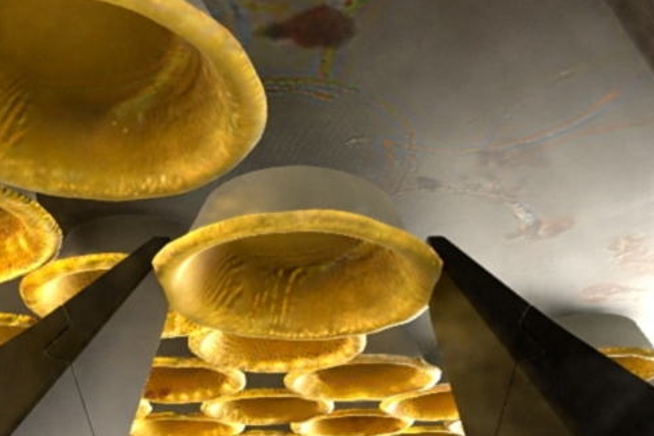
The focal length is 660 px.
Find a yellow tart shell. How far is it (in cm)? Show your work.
Position in the image: (269, 226)
Opposite edges: (157, 252), (436, 252)
Size in pixels = 436 − 157 = 279 px
Actual size ≈ 5.6 cm
Depth = focal length × actual size / size in pixels = 660 × 5.6 / 279 = 13.2 cm
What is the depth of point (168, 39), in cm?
12.5
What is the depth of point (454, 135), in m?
0.16
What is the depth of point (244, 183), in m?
0.14
